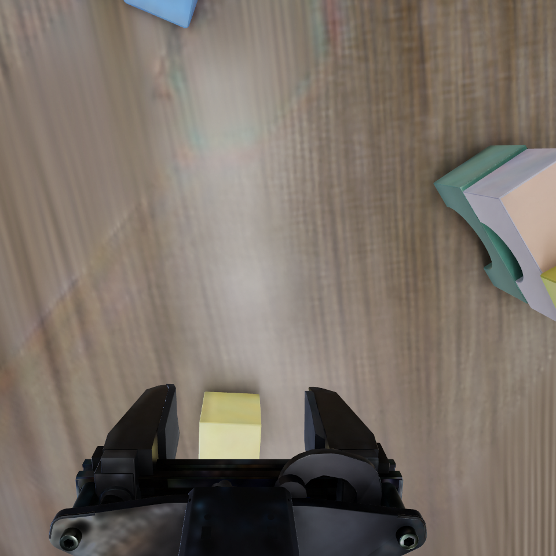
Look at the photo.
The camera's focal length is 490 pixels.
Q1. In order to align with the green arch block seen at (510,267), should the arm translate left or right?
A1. right

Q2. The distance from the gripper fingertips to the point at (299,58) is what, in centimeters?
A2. 15.4 cm

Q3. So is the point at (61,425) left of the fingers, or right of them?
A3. left

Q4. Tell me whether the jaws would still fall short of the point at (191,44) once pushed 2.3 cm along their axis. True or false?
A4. true

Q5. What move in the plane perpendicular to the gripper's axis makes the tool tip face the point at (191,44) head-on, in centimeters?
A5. left: 2.2 cm and up: 14.8 cm

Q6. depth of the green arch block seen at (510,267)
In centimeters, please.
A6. 20.8 cm

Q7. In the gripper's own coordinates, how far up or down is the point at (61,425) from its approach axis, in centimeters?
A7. down: 3.9 cm

